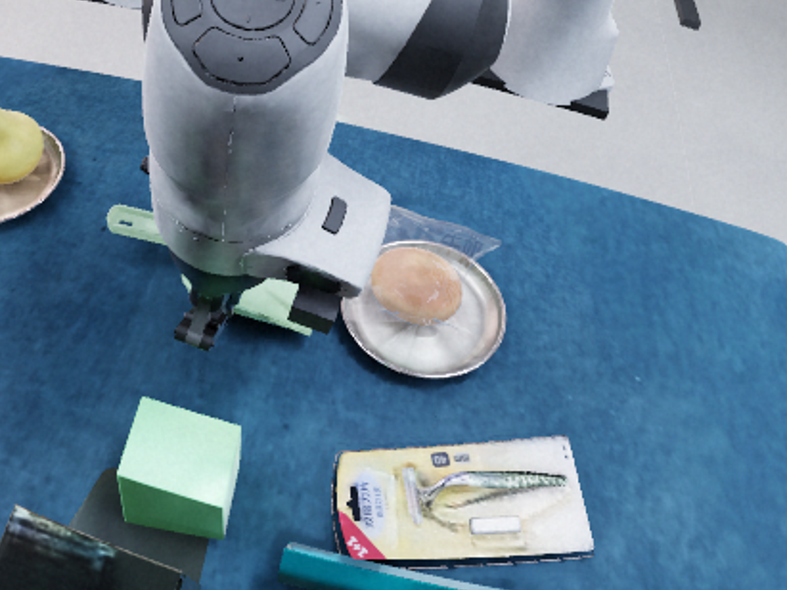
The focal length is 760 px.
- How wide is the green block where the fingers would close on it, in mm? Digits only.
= 72
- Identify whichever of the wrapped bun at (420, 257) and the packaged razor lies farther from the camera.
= wrapped bun
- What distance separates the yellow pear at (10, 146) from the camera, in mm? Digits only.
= 631
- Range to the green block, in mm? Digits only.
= 449
